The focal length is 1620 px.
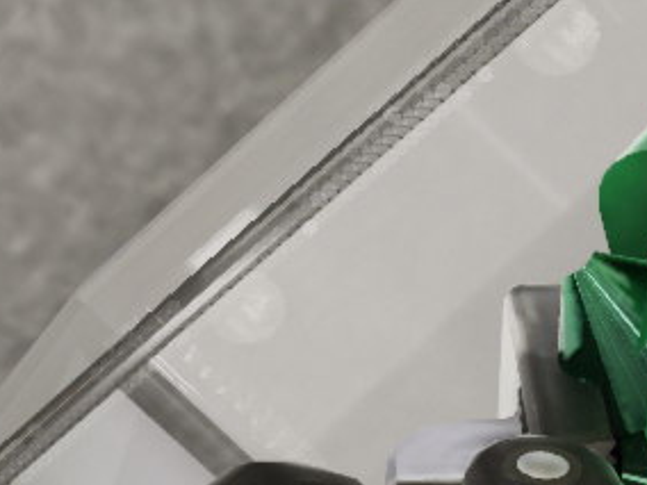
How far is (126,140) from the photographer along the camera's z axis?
19.8 centimetres

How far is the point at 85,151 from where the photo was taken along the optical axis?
0.653ft

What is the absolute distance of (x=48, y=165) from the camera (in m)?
0.200

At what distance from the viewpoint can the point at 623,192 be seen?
0.155 m

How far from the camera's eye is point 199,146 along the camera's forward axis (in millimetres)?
199
